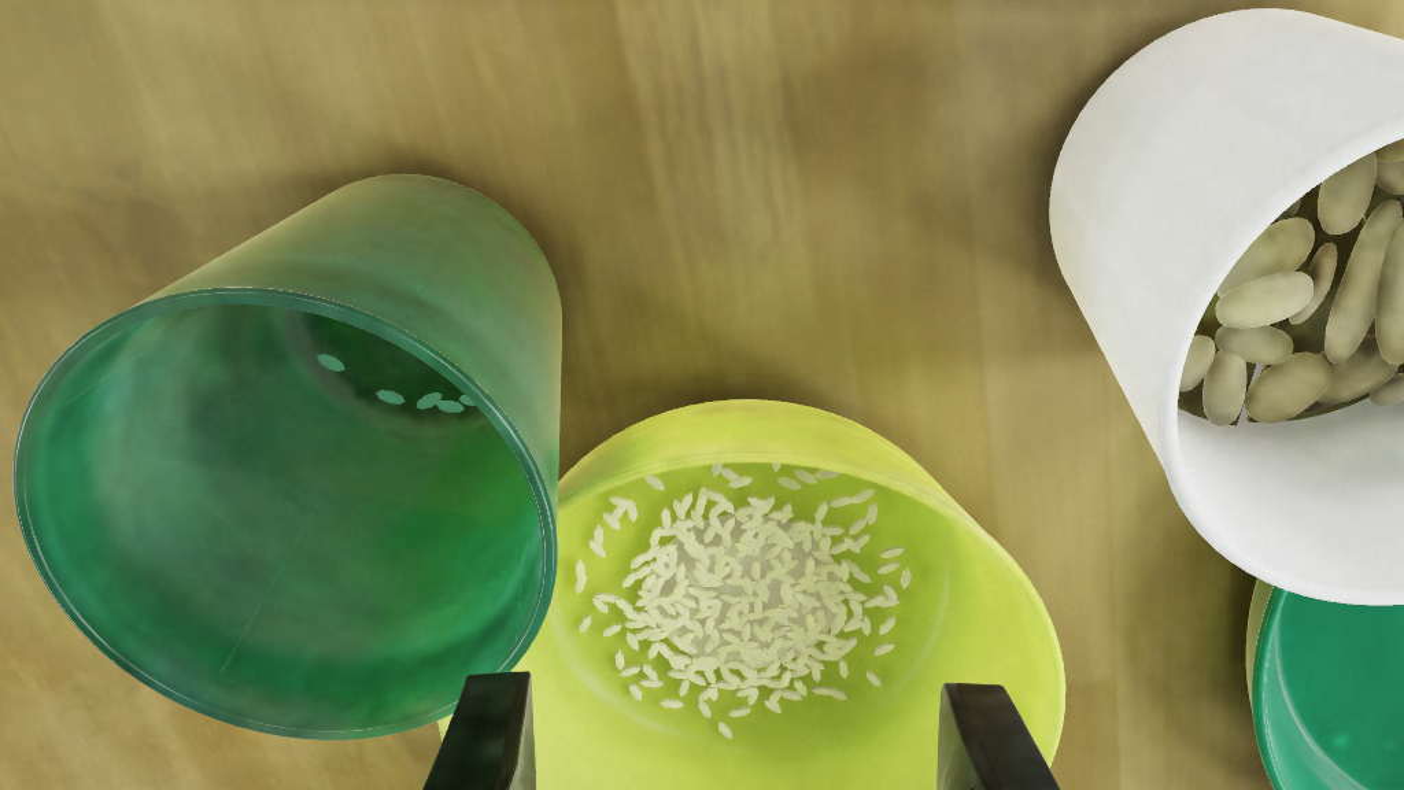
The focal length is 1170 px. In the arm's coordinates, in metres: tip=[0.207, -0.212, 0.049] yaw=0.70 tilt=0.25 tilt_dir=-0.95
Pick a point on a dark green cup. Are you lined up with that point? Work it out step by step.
Dark green cup: pixel (398, 538)
Spot straight below the gripper: (735, 456)
Error right in the picture ≈ -0.062 m
Error up in the picture ≈ -0.024 m
Picture right, in the arm's axes = (cos(yaw), sin(yaw)) = (cos(0.70), sin(0.70)) = (0.765, 0.644)
Picture up, in the arm's axes = (-sin(yaw), cos(yaw)) = (-0.644, 0.765)
Move = error right * picture right + error up * picture up = -0.062 * (0.765, 0.644) + (-0.024) * (-0.644, 0.765) = (-0.032, -0.058) m
New position = tip + move = (0.207, -0.212) + (-0.032, -0.058) = (0.175, -0.270) m
Distance to move = sqrt((-0.032)^2 + (-0.058)^2) = 0.066 m
Lined up (within 0.02 m)? 0.066 >= 0.02, so no
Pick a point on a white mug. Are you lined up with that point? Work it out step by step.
White mug: pixel (1162, 151)
Spot straight below the gripper: (735, 456)
Error right in the picture ≈ 0.062 m
Error up in the picture ≈ 0.054 m
Picture right, in the arm's axes = (cos(yaw), sin(yaw)) = (cos(0.70), sin(0.70)) = (0.765, 0.644)
Picture up, in the arm's axes = (-sin(yaw), cos(yaw)) = (-0.644, 0.765)
Move = error right * picture right + error up * picture up = 0.062 * (0.765, 0.644) + 0.054 * (-0.644, 0.765) = (0.013, 0.081) m
New position = tip + move = (0.207, -0.212) + (0.013, 0.081) = (0.220, -0.131) m
Distance to move = sqrt(0.013^2 + 0.081^2) = 0.082 m
Lined up (within 0.02 m)? 0.082 >= 0.02, so no
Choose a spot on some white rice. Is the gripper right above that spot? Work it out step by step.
White rice: pixel (702, 587)
Spot straight below the gripper: (735, 456)
Error right in the picture ≈ -0.006 m
Error up in the picture ≈ -0.060 m
Picture right, in the arm's axes = (cos(yaw), sin(yaw)) = (cos(0.70), sin(0.70)) = (0.765, 0.644)
Picture up, in the arm's axes = (-sin(yaw), cos(yaw)) = (-0.644, 0.765)
Move = error right * picture right + error up * picture up = -0.006 * (0.765, 0.644) + (-0.060) * (-0.644, 0.765) = (0.034, -0.050) m
New position = tip + move = (0.207, -0.212) + (0.034, -0.050) = (0.241, -0.262) m
Distance to move = sqrt(0.034^2 + (-0.050)^2) = 0.060 m
Lined up (within 0.02 m)? 0.060 >= 0.02, so no
